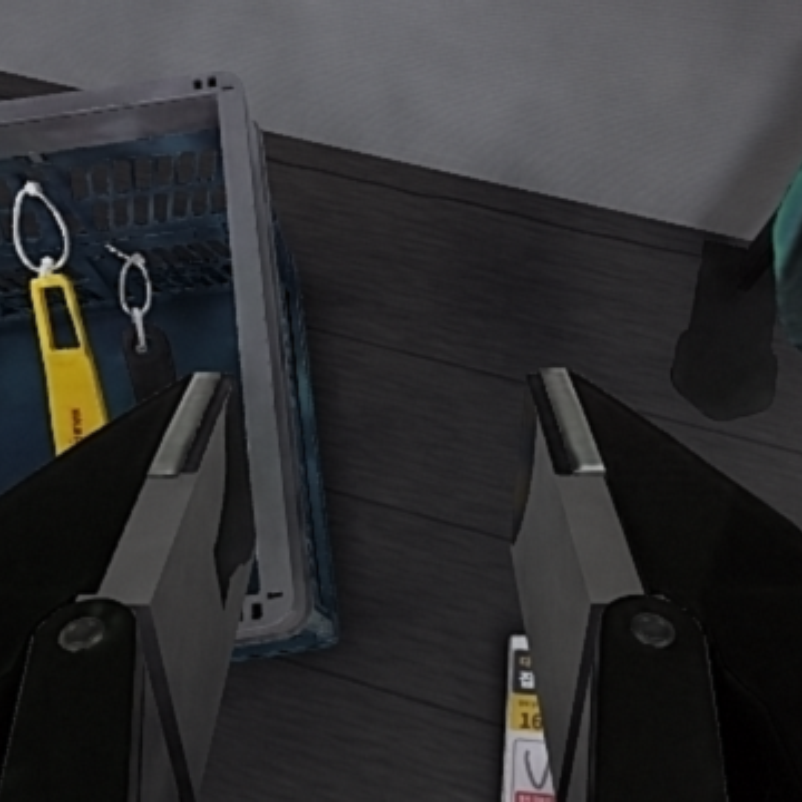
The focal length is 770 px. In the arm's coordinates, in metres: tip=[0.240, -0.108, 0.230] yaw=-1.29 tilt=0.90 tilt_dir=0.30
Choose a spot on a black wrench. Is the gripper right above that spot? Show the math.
Black wrench: pixel (154, 368)
Spot straight below the gripper: (407, 624)
Error right in the image ≈ -0.113 m
Error up in the image ≈ 0.109 m
Image right, in the arm's axes = (cos(yaw), sin(yaw)) = (cos(-1.29), sin(-1.29)) = (0.277, -0.961)
Image up, in the arm's axes = (-sin(yaw), cos(yaw)) = (0.961, 0.277)
Move = error right · image right + error up · image up = -0.113 · (0.277, -0.961) + 0.109 · (0.961, 0.277) = (0.073, 0.139) m
Target = tip + move = (0.240, -0.108) + (0.073, 0.139) = (0.313, 0.031) m
Distance to move = √(0.073² + 0.139²) = 0.157 m
Lined up (within 0.02 m)? 0.157 ≥ 0.02, so no
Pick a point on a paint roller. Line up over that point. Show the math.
Paint roller: pixel (83, 404)
Spot straight below the gripper: (407, 624)
Error right in the image ≈ -0.132 m
Error up in the image ≈ 0.083 m
Image right, in the arm's axes = (cos(yaw), sin(yaw)) = (cos(-1.29), sin(-1.29)) = (0.277, -0.961)
Image up, in the arm's axes = (-sin(yaw), cos(yaw)) = (0.961, 0.277)
Move = error right · image right + error up · image up = -0.132 · (0.277, -0.961) + 0.083 · (0.961, 0.277) = (0.043, 0.150) m
Target = tip + move = (0.240, -0.108) + (0.043, 0.150) = (0.283, 0.042) m
Distance to move = √(0.043² + 0.150²) = 0.156 m
Lined up to begin with (within 0.02 m)? 0.156 ≥ 0.02, so no
